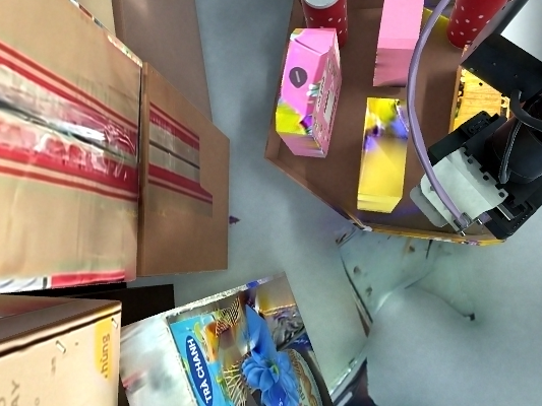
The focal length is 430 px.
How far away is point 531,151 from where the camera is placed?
14.72 inches

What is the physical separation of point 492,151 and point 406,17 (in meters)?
0.206

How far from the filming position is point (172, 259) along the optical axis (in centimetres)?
49.6

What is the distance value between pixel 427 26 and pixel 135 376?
370mm

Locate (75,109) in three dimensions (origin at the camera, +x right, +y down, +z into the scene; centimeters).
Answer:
(-15.6, -7.5, 34.1)

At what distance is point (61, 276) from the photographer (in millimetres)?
323

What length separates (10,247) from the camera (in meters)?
0.276

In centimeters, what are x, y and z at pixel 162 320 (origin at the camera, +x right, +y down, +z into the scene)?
(-9.5, 10.2, 37.4)

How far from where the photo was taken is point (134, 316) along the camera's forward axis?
0.589m

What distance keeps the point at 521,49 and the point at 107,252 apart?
36.5 centimetres

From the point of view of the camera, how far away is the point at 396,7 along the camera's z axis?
515 millimetres

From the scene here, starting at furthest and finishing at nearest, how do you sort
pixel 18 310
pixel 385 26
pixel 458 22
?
pixel 458 22, pixel 385 26, pixel 18 310

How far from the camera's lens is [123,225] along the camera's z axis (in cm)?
40.8

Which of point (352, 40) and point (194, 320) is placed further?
point (352, 40)

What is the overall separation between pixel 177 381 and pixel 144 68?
0.308 m

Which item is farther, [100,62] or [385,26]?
[385,26]

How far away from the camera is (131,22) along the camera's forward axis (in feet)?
1.602

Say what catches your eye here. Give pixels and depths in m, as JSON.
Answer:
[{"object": "carton", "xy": [170, 217], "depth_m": 0.493}, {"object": "yellow box", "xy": [384, 146], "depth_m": 0.478}, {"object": "pink box", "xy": [309, 62], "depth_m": 0.509}]
